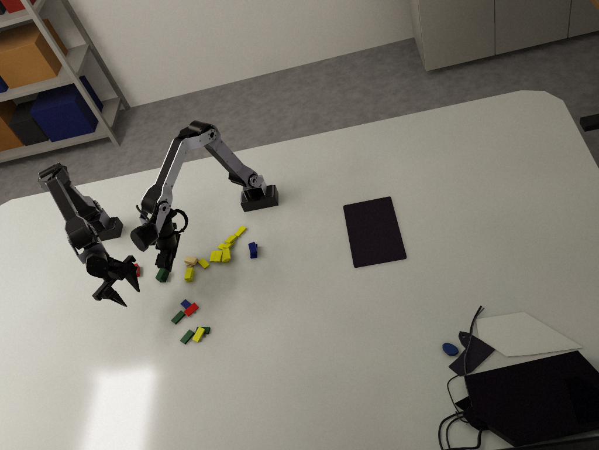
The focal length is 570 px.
**check: width of the mat located at (371,242) < 0.2 ft?
A. Yes
B. No**
B

